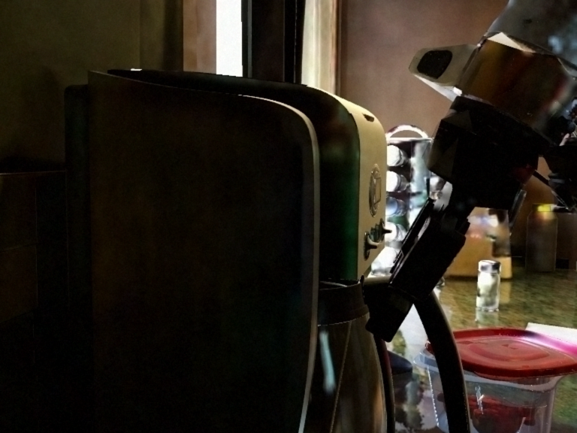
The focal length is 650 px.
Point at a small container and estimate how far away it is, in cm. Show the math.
Position in the image: (489, 271)
Edge pixels: (487, 309), (490, 260)
Size in pixels = sqrt((490 - 487)^2 + (309 - 260)^2) = 49 px
True size: about 9.7 cm
Distance from the camera = focal length * true size / size in pixels = 650 * 9.7 / 49 = 128.7 cm
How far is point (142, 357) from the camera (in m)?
0.45
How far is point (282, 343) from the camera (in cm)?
41.9
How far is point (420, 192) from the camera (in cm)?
145.5
